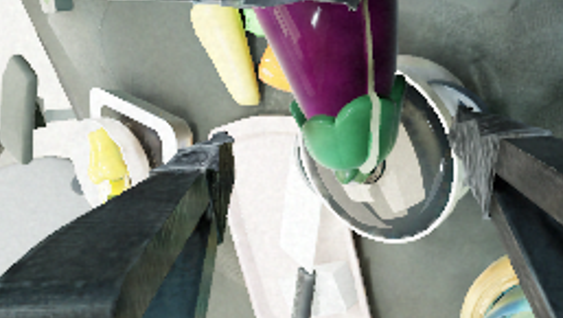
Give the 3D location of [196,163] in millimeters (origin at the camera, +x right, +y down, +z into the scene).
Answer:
(-20, 1, 127)

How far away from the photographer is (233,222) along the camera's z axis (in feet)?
1.740

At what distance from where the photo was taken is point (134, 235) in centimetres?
9.2

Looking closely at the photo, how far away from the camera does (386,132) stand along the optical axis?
13.7 centimetres

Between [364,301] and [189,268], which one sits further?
[364,301]

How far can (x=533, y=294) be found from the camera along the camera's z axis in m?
0.115

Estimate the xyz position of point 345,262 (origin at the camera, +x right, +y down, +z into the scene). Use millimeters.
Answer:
(53, 85, 451)

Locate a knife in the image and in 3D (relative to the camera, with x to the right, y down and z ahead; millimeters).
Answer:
(307, 207), at (22, 38, 437)

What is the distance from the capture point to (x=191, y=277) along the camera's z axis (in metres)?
0.122

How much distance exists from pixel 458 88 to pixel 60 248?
0.244 metres

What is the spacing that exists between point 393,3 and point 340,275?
0.344 metres

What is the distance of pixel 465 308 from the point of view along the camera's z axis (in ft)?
0.773

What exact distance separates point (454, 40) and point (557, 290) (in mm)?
246

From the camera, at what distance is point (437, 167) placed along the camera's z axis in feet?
0.966

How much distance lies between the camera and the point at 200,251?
0.413 feet

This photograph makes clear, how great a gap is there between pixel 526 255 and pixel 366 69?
0.055 m
